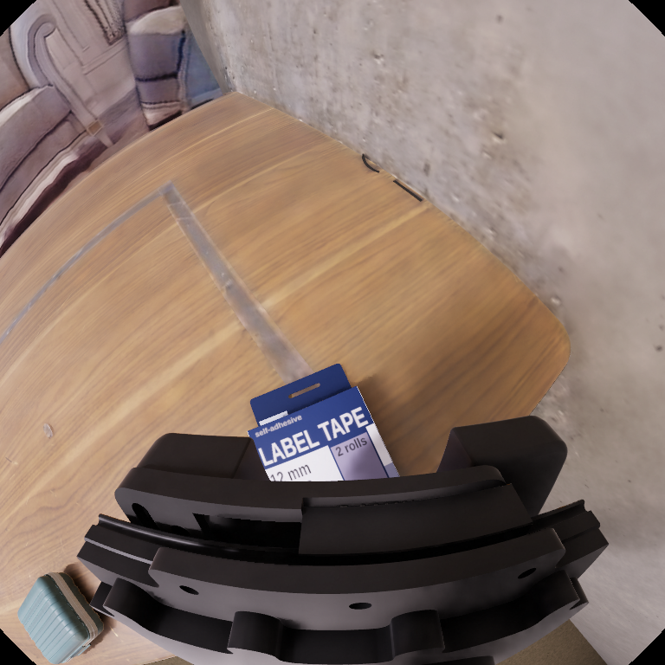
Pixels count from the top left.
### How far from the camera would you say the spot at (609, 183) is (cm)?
Roughly 13.1 cm

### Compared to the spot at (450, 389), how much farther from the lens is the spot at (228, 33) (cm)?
Roughly 13.1 cm

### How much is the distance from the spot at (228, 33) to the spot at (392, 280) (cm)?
Roughly 58.4 cm

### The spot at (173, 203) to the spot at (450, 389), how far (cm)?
Roughly 38.2 cm

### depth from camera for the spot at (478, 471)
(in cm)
Roughly 3.6 cm

